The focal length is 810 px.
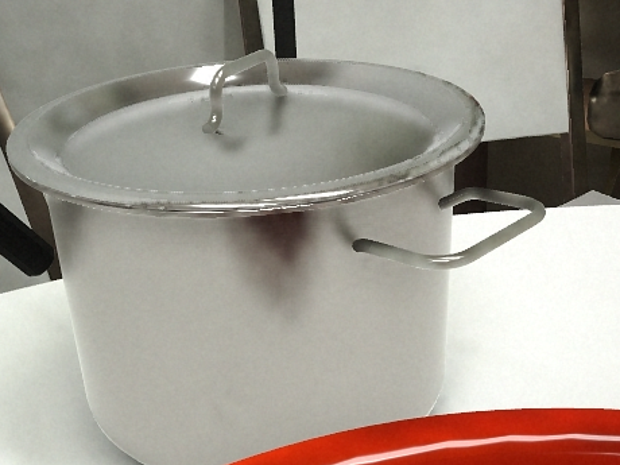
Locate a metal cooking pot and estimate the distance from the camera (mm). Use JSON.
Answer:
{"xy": [205, 392], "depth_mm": 155}

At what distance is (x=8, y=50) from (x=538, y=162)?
1088 mm

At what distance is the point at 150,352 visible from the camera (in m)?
0.155

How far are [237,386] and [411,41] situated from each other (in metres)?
0.963

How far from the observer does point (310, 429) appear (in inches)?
6.28

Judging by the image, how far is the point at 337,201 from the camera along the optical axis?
0.135 m

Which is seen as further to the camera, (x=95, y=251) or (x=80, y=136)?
(x=80, y=136)

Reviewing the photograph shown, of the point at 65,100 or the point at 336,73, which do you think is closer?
the point at 65,100

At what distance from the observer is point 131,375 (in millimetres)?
160

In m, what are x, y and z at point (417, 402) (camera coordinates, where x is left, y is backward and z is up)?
(-0.023, -0.175, -0.037)

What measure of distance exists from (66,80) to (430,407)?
2.643 ft

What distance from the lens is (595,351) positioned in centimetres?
21.1

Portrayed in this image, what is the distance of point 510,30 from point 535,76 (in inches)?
2.73

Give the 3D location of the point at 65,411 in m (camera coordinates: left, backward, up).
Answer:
(0.059, -0.196, -0.044)

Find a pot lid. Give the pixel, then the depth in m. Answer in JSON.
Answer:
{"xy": [179, 146], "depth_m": 0.161}

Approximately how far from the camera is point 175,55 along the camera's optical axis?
101.5 centimetres

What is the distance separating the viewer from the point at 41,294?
25.0 cm

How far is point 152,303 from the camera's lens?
5.88 inches

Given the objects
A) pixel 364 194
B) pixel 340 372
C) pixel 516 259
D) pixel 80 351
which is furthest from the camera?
pixel 516 259
